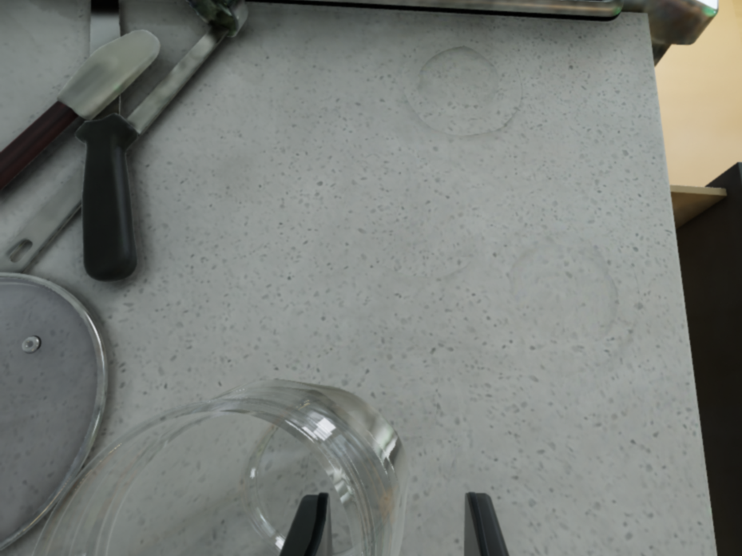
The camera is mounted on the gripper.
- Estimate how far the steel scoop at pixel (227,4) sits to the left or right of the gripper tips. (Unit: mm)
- left 137 mm
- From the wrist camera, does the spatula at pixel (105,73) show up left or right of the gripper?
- left
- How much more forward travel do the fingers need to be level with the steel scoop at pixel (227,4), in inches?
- 9.3 in
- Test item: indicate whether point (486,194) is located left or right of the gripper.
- right
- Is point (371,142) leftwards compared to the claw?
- yes
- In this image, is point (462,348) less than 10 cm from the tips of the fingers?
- no
